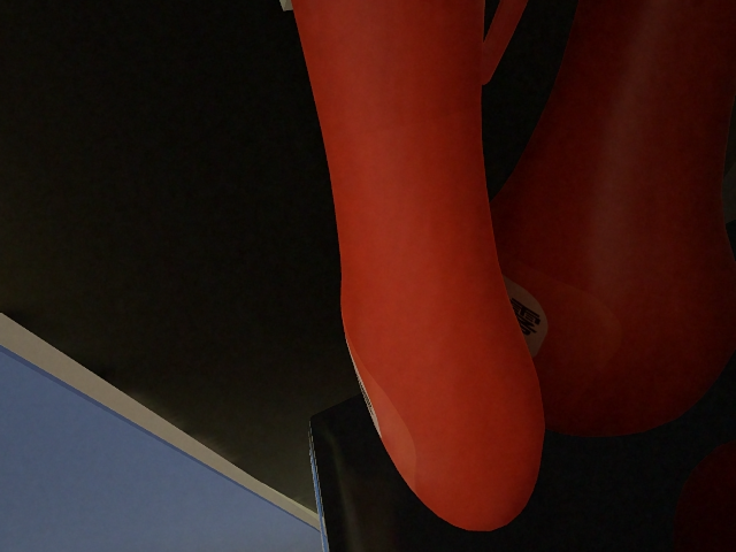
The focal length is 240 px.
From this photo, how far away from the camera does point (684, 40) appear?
4.3 centimetres

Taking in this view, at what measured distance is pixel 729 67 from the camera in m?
0.04

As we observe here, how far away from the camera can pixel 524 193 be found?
0.244 ft

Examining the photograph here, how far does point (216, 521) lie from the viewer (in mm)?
111

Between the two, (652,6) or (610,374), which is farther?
(610,374)

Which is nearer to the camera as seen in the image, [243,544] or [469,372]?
[469,372]

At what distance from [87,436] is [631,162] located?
149 millimetres

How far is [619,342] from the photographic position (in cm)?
6.4

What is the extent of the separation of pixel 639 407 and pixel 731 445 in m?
0.02

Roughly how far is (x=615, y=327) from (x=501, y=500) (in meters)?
0.05

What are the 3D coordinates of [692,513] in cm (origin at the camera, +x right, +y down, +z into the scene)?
(8.9, 6.5, 6.6)

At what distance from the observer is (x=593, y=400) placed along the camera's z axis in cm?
7.7

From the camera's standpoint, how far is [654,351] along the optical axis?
0.06m

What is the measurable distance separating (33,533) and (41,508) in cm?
1.6

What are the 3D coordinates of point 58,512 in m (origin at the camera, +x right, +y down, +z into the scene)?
(-0.098, 0.075, 0.076)

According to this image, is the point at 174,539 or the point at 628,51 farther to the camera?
the point at 174,539

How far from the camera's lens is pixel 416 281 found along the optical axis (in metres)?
0.04
